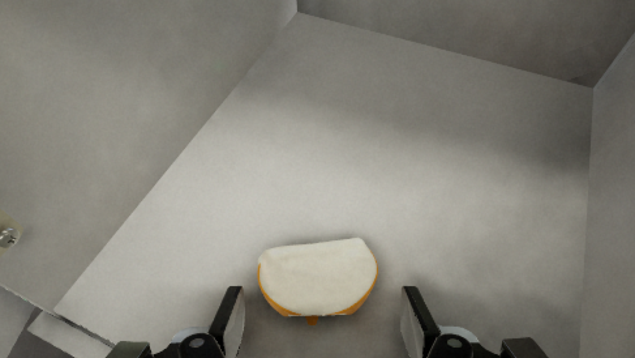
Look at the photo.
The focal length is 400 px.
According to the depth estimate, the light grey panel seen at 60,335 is 194 mm from the camera.
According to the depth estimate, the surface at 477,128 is 265 mm from the camera.
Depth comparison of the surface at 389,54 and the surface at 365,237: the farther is the surface at 389,54.
